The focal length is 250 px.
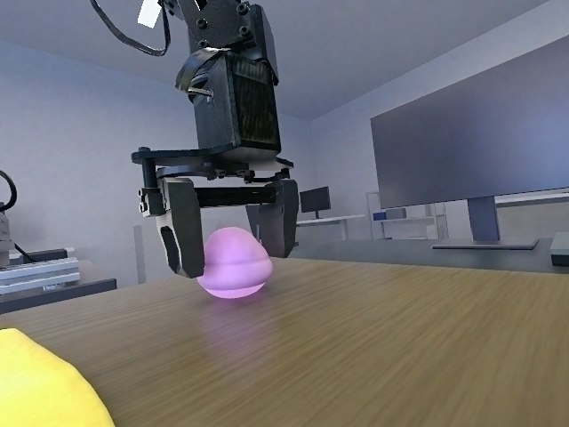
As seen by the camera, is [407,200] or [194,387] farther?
[407,200]

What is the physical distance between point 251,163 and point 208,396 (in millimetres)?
118

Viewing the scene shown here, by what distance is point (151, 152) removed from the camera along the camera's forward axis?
4.69 inches

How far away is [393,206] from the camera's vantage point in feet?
2.815

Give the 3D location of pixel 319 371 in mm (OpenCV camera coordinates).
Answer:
(9, 43, 68)

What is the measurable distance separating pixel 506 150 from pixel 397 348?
79.0 centimetres

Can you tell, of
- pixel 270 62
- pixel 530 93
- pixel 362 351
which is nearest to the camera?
pixel 362 351

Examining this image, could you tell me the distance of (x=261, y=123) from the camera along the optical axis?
0.422 feet

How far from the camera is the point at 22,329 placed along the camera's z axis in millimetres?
131

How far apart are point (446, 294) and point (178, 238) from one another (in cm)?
12.6

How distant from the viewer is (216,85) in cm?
12.9

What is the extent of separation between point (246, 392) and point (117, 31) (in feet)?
0.900

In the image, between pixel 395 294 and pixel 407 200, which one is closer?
pixel 395 294

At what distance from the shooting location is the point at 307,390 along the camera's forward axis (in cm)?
6.1

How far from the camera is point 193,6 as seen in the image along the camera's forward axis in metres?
0.136

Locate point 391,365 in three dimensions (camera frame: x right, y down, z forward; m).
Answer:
(0.029, 0.040, 0.067)

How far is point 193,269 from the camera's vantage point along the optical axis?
122mm
